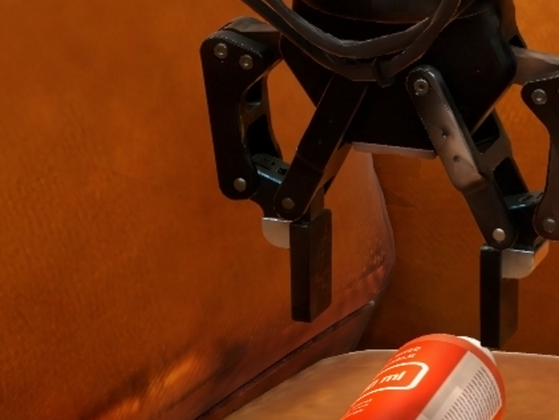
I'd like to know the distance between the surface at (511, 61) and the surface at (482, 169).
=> 38 millimetres
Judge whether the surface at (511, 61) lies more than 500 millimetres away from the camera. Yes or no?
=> Yes
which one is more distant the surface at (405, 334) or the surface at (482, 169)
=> The surface at (405, 334)
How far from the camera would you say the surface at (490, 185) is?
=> 976 millimetres
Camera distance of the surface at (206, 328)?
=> 1140 millimetres
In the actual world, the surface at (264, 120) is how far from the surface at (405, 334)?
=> 290 millimetres
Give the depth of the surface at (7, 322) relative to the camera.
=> 1025 millimetres
